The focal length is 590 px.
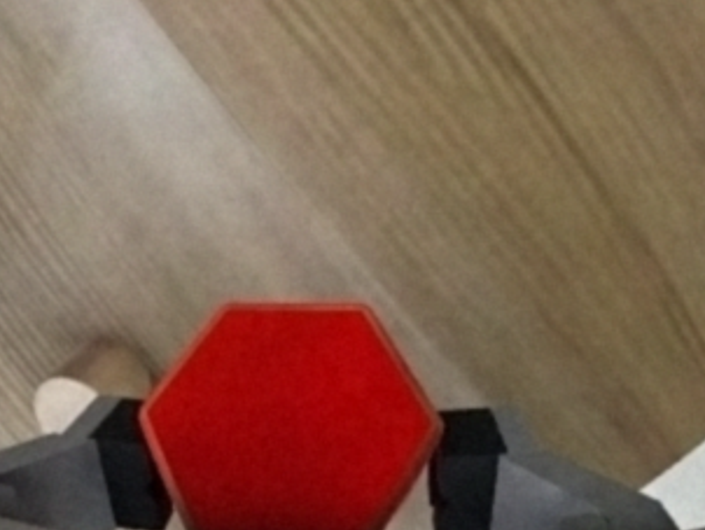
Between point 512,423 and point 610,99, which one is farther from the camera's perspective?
point 610,99

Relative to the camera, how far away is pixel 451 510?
0.082m

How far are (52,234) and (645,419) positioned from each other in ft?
0.676

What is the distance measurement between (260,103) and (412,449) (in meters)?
0.110

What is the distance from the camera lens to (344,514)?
0.071 meters

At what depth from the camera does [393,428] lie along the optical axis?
0.251 feet

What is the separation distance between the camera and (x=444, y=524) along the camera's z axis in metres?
0.083

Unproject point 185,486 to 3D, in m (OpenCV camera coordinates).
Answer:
(-0.022, 0.030, 0.073)

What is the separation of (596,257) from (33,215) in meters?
0.175

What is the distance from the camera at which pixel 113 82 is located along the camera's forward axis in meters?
0.155

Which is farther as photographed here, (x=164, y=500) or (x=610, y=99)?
(x=610, y=99)

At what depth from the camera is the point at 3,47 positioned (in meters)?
0.152

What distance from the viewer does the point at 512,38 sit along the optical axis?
145mm

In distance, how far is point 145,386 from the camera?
18.0 centimetres

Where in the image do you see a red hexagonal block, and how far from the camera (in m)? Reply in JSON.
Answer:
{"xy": [269, 437], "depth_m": 0.077}

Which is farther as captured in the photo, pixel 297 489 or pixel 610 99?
pixel 610 99

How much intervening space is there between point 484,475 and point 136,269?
128 mm

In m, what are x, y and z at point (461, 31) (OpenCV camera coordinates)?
(0.029, -0.062, 0.145)
